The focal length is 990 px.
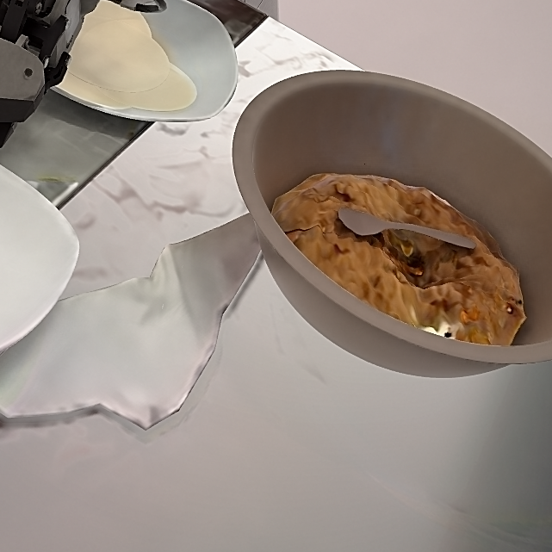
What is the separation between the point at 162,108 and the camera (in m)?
0.77

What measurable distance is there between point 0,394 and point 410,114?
1.304 ft

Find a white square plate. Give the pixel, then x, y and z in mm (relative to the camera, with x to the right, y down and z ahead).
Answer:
(200, 37), at (-65, -206, 857)

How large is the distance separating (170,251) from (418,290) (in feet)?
0.59

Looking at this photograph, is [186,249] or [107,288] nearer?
[107,288]

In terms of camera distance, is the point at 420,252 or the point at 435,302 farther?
the point at 420,252

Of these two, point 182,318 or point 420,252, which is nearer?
point 182,318

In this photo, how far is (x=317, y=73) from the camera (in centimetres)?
74.6

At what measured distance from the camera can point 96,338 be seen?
60.8cm

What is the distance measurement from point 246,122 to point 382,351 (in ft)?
0.60

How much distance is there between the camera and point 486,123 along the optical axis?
78.1 centimetres

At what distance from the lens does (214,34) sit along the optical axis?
859 millimetres

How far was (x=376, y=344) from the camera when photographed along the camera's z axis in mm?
617

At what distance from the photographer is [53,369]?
0.58 meters

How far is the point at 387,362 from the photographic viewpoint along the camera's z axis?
25.02 inches

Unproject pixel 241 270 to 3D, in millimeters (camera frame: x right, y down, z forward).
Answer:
(-24, -4, 690)

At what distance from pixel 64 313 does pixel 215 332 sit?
9.6 cm

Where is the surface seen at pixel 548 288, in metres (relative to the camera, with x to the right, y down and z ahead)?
(0.205, 0.009, 0.734)
